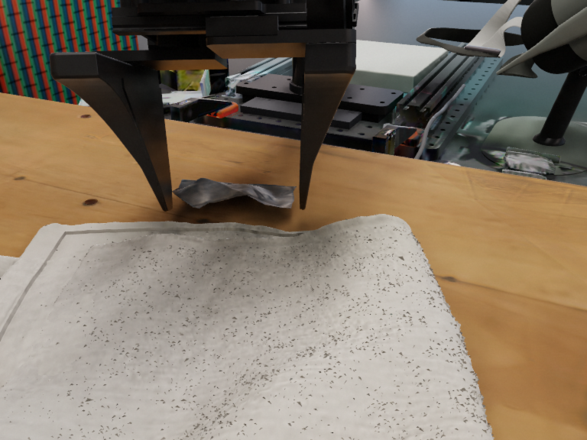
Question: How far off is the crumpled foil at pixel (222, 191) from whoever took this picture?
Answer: Looks like 35.2 centimeters.

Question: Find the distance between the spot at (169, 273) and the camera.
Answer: Roughly 28.0 centimeters from the viewpoint.

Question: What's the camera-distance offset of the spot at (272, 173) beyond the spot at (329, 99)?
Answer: The gap is 14.0 centimeters.

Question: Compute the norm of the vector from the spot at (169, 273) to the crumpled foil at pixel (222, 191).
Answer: 8.5 centimeters or so.

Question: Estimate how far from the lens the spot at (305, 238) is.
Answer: The spot at (305, 238) sits about 29.7 centimeters away.

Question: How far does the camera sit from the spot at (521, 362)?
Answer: Roughly 24.4 centimeters from the viewpoint.

